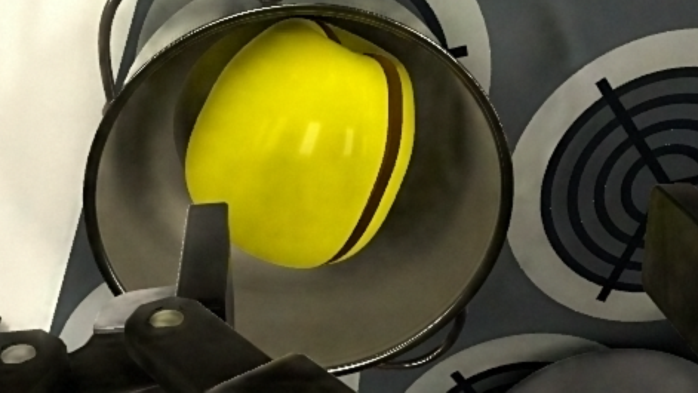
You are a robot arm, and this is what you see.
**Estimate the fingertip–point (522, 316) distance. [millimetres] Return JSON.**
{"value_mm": 184}

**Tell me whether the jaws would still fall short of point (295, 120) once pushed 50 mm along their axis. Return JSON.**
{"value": true}

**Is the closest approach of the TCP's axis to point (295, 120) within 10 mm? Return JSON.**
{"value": false}

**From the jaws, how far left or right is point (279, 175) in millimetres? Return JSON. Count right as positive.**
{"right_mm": -28}

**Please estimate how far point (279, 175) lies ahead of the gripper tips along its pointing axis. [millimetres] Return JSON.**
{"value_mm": 62}

